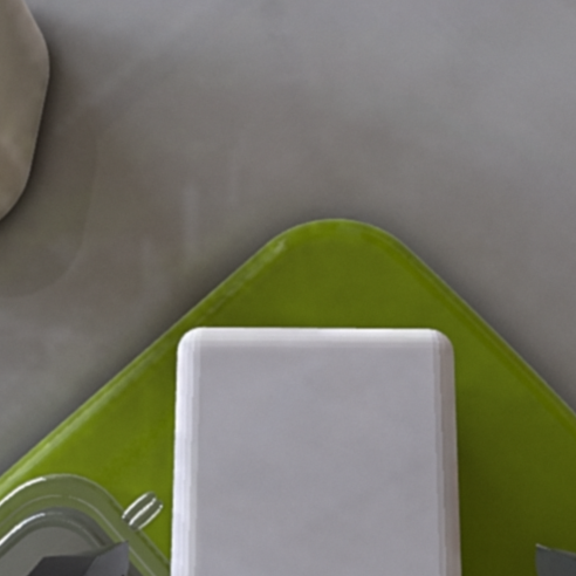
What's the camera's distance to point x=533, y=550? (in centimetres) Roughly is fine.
It's 33 cm away.
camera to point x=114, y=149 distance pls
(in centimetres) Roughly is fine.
Maybe 41 cm.
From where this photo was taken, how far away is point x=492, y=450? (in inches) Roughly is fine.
Close to 13 in.
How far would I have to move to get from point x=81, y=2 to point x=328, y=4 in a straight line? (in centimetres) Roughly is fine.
roughly 12 cm
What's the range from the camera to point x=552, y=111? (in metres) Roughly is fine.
It's roughly 0.41 m from the lens.
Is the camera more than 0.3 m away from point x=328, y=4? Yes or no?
yes
